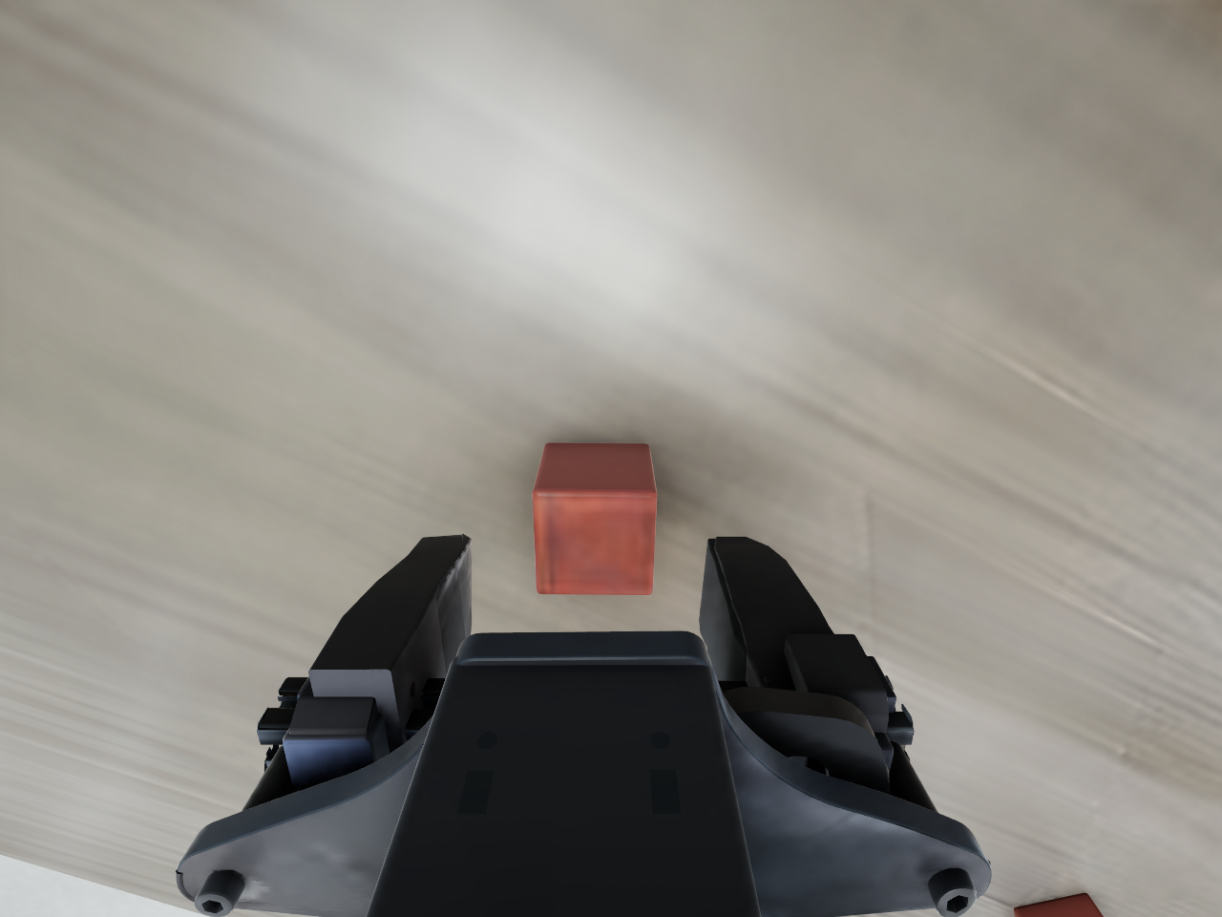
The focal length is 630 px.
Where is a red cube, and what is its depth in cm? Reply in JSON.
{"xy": [610, 548], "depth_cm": 15.0}
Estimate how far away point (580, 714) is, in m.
0.06
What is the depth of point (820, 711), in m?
0.08
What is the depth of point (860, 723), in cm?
8.2
